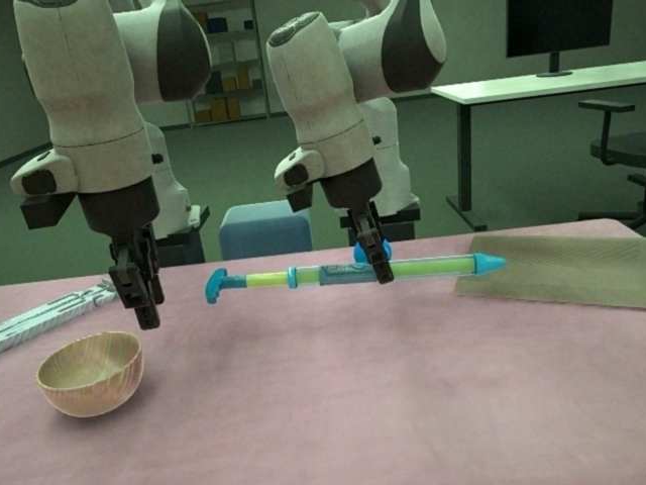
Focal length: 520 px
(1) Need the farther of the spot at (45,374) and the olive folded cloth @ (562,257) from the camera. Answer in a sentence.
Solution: Of the spot at (45,374) and the olive folded cloth @ (562,257), the one farther from the camera is the olive folded cloth @ (562,257).
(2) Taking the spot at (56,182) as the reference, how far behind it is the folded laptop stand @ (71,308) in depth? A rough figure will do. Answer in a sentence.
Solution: How much farther the folded laptop stand @ (71,308) is than the spot at (56,182) from the camera: 14 inches.
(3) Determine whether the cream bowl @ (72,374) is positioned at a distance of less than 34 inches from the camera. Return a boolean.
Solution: True
